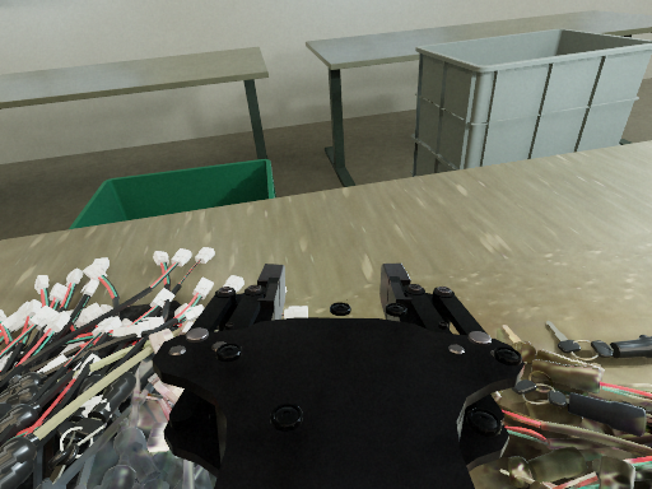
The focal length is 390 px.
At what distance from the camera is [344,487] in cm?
6.3

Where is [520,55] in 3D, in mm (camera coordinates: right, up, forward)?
(688, 669, 1386)

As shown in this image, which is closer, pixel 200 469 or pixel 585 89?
pixel 200 469

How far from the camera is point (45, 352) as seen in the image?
0.420m

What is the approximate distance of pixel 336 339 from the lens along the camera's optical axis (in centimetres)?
10.3

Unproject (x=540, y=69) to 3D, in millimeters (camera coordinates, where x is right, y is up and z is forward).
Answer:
(564, 461, 1030)

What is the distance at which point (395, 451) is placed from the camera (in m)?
0.070

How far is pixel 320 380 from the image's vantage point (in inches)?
3.45

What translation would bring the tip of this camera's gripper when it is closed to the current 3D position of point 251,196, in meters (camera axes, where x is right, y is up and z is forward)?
(-0.274, 0.189, 1.256)

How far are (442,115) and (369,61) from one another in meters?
0.855

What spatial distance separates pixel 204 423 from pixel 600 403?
0.357 metres

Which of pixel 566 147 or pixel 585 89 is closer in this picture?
pixel 585 89

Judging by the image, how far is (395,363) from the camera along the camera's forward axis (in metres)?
0.094

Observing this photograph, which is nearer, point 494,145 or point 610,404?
point 610,404

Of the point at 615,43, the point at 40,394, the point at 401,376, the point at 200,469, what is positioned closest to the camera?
the point at 401,376

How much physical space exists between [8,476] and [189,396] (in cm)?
27.4

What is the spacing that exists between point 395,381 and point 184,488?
256mm

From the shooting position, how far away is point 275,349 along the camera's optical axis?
0.323 feet

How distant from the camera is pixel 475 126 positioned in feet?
3.538

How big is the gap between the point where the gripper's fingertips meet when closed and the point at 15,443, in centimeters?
28.7

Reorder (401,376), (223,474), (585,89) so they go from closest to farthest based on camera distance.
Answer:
(223,474)
(401,376)
(585,89)

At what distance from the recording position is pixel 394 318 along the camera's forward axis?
0.134 metres

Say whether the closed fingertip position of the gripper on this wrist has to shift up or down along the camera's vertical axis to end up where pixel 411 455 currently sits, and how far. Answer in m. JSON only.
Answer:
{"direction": "down", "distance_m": 0.022}

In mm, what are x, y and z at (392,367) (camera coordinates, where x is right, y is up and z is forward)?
(16, -29, 92)

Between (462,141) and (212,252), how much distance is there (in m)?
0.818

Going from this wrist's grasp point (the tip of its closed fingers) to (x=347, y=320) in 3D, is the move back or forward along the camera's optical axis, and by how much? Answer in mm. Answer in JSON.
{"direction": "back", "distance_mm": 55}

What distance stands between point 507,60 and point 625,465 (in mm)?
1428
